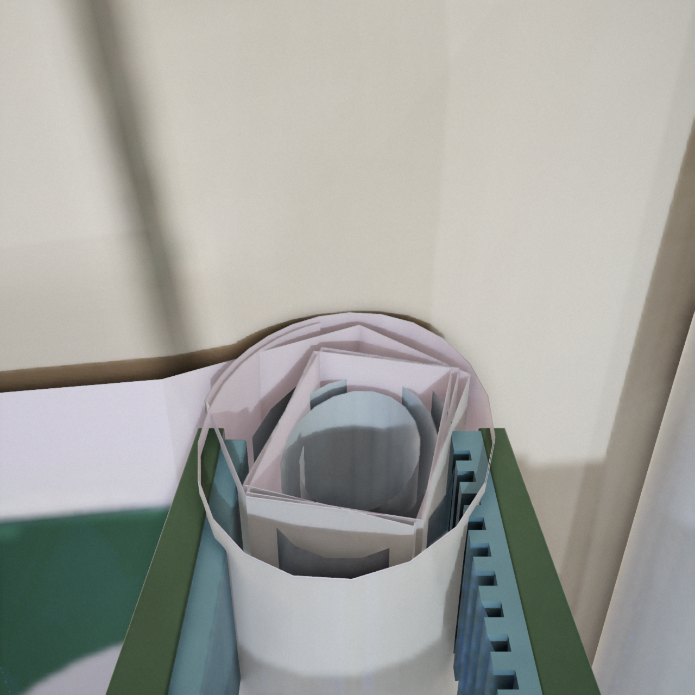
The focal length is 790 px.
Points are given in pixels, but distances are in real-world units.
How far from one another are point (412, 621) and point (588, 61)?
8.0 centimetres

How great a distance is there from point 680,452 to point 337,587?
2.76 inches

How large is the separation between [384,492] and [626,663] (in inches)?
2.51

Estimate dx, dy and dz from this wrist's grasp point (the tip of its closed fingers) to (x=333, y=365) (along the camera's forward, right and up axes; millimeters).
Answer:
(8, -3, 19)

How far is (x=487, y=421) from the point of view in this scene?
107mm

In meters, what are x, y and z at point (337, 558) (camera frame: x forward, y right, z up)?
(0.089, -0.001, -0.024)

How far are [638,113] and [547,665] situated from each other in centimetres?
8.2

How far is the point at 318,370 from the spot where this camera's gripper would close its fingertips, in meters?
0.020

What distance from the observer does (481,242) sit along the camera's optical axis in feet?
0.409

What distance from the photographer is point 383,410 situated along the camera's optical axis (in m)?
0.117

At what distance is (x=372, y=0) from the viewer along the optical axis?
4.04 inches

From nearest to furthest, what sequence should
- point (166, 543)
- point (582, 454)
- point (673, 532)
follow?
point (166, 543) → point (673, 532) → point (582, 454)

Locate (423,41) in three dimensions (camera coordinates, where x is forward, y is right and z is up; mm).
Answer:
(107, 10, 41)

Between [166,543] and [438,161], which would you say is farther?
[438,161]

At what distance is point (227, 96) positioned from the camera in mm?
106

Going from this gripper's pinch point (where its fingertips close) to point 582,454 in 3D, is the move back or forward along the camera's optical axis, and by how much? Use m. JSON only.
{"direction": "forward", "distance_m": 0.044}

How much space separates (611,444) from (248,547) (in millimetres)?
86

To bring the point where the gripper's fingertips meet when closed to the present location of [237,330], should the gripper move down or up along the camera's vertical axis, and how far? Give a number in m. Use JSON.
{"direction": "up", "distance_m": 0.024}

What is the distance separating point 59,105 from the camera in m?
0.102

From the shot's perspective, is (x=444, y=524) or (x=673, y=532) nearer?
(x=444, y=524)

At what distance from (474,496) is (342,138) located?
5.3 centimetres

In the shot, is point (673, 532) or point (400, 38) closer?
point (400, 38)

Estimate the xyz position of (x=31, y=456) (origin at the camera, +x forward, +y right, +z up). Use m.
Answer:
(0.114, -0.046, -0.016)

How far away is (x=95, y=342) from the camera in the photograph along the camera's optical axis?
0.121 meters

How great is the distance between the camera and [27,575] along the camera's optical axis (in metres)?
0.127

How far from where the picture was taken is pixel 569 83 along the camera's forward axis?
114 mm

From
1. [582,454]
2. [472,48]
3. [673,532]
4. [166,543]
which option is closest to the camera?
[166,543]
